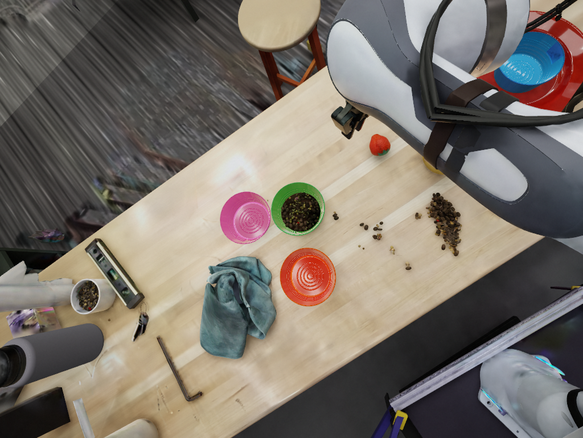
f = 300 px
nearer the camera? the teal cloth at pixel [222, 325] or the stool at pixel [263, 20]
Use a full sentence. Measured from the camera, the closer of the teal cloth at pixel [222, 325] and the stool at pixel [263, 20] is the teal cloth.
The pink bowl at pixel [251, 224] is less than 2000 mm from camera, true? Yes.
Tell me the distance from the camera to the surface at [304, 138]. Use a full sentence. In camera coordinates, the surface at [304, 138] has a depth of 726 mm.
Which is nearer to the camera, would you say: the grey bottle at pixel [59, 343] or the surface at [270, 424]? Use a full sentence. Out of the grey bottle at pixel [59, 343] and the surface at [270, 424], closest to the camera is the grey bottle at pixel [59, 343].
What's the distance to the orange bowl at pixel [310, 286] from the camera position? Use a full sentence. The estimated depth of the orange bowl at pixel [310, 286] from the camera is 662 mm.
